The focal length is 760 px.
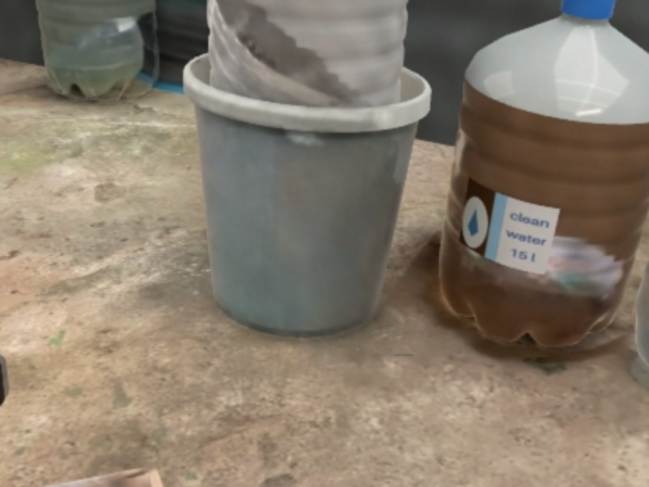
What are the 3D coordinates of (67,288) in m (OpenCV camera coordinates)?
(-0.355, 0.063, 1.083)

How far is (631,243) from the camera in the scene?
920 mm

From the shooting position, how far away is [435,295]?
1.087 m

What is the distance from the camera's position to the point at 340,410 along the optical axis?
864 mm

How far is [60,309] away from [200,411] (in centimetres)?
29.7

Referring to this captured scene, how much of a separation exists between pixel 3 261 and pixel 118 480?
694 mm

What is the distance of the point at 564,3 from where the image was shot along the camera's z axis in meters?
0.866

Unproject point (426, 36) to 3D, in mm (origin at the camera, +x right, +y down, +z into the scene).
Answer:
(205, -413, 1512)

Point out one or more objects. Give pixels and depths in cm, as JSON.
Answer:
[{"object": "grey plastic bucket", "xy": [271, 197], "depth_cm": 87.9}, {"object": "large greenish water bottle", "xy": [94, 24], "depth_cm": 160.2}]

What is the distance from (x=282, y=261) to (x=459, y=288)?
242 mm

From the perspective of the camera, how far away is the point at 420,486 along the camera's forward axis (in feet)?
2.551

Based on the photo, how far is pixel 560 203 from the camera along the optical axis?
2.813 ft

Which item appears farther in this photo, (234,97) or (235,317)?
(235,317)

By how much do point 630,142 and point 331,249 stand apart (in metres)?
0.365

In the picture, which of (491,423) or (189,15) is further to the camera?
(189,15)

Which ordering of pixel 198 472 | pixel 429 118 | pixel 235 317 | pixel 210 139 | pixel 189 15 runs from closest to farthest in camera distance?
1. pixel 198 472
2. pixel 210 139
3. pixel 235 317
4. pixel 429 118
5. pixel 189 15

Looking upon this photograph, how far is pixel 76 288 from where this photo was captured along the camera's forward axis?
3.555 ft

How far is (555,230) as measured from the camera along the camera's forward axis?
874 mm
